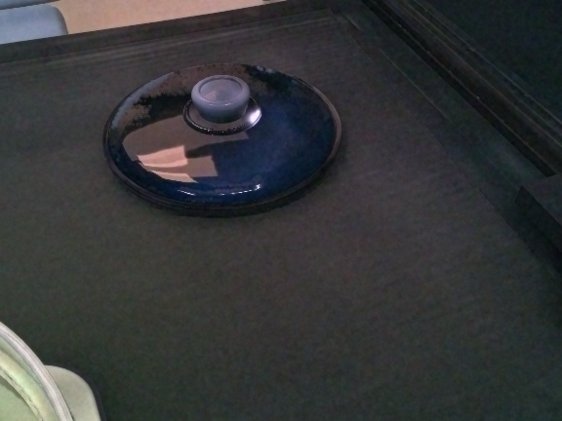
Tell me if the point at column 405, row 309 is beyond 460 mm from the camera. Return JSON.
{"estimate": false}
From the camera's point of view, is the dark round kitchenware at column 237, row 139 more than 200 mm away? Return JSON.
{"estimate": true}
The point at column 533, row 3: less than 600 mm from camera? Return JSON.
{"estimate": true}
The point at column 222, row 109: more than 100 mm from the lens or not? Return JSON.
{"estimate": true}
